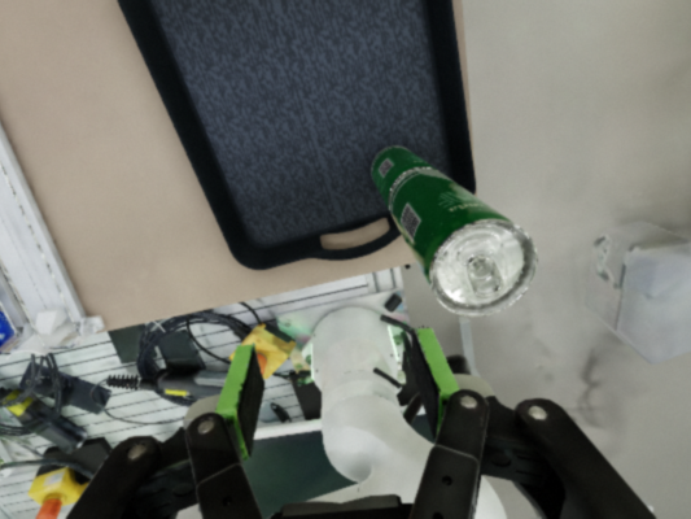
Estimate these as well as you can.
[request] Depth to the green soda can at pixel [498, 270], please. Round it.
[reply] 18 centimetres
[request] Guess how far the point at [214, 117] is from the lens. Round it.
[reply] 39 centimetres
[request] the camera and the point at [336, 496] more than 20 centimetres apart? (yes/no)
[reply] yes
[request] The point at [21, 179] or the point at [667, 52], which one's closer?
[reply] the point at [21, 179]
[request] Does the camera see the point at [367, 17] from a shorter distance than the point at [219, 319]? (yes/no)
[reply] yes
[request] Depth estimate for the point at [498, 349], please. Round it.
[reply] 168 centimetres
[request] What is the distance between the point at [219, 319] and the green soda can at pixel [498, 270], measured point to point? Round it.
[reply] 56 centimetres
[request] I'd like to know the distance between the point at [21, 179] and the point at [214, 117]. Round it.
[reply] 23 centimetres
